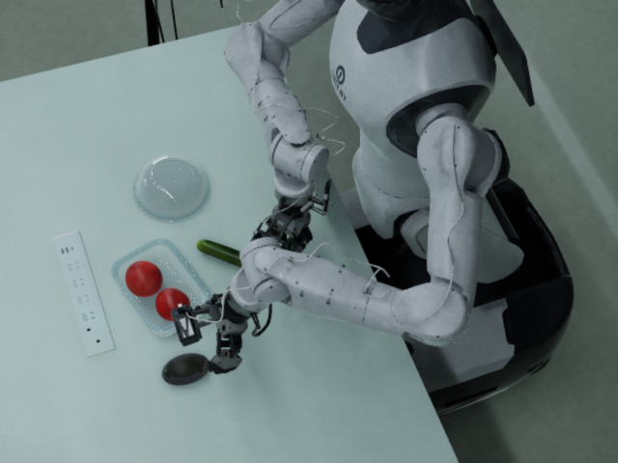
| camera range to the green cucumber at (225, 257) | 2.45 meters |
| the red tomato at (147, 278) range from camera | 2.37 meters |
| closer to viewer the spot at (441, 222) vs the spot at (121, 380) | the spot at (441, 222) |
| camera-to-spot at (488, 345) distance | 2.86 meters |
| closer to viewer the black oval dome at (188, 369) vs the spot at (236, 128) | the black oval dome at (188, 369) |
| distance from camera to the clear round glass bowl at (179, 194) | 2.49 meters |
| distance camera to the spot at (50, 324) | 2.37 meters |
